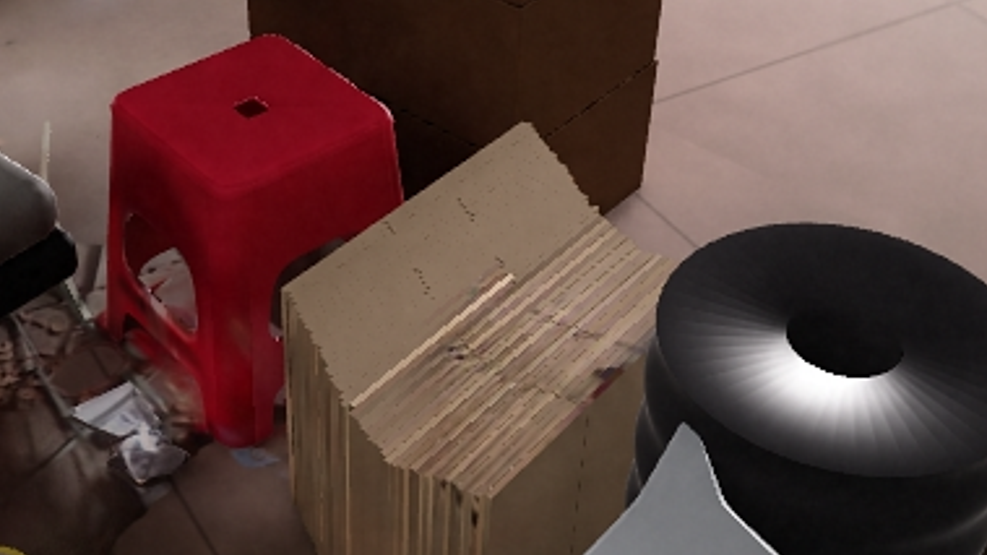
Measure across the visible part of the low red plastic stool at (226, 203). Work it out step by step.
Real size ≈ 38.8 cm
Edge pixels: (152, 335), (311, 54)
Apparent size = √((311 - 152)² + (335 - 54)²) = 323 px
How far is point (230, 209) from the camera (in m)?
1.67
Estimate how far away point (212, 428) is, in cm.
185.3
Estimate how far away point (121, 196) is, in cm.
184.4
